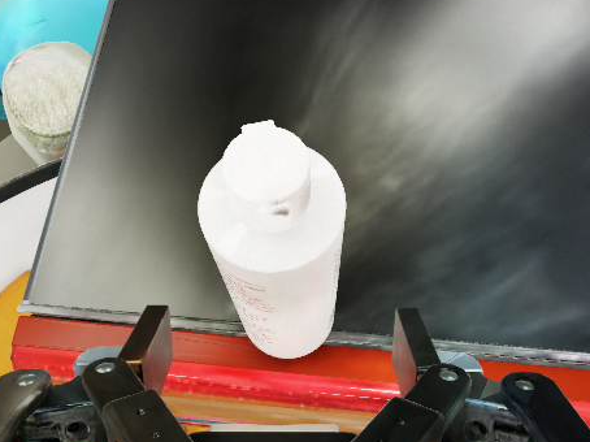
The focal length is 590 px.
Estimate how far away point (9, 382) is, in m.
0.146
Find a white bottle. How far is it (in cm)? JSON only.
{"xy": [263, 274], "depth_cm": 19.0}
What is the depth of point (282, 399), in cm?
31.8
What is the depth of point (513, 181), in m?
0.355
